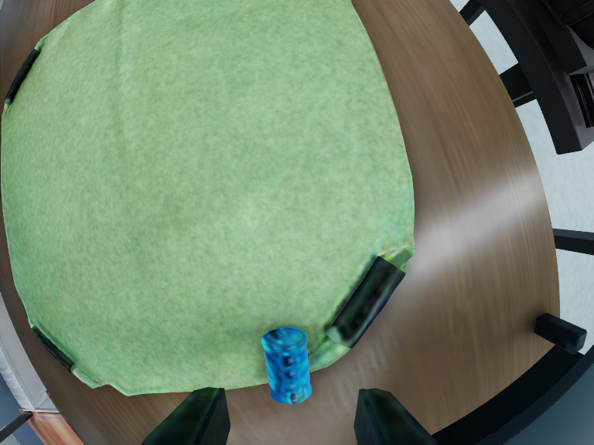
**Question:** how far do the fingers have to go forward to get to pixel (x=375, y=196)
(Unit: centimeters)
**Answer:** About 4.8 cm along the axis.

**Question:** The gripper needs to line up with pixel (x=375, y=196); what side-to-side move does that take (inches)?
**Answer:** Close to 1.6 in to the right.

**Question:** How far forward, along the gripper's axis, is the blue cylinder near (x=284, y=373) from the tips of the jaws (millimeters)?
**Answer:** Something like 26 mm.

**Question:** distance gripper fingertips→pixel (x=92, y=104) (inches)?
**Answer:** 7.9 in from the fingertips.

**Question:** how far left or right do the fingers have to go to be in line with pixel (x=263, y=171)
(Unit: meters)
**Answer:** 0.015 m to the left to line up with pixel (x=263, y=171).

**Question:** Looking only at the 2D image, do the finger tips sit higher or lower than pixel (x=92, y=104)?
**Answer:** In the 2D image, the finger tips appear lower than pixel (x=92, y=104).

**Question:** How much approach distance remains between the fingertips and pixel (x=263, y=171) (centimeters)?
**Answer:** 4.7 cm more.

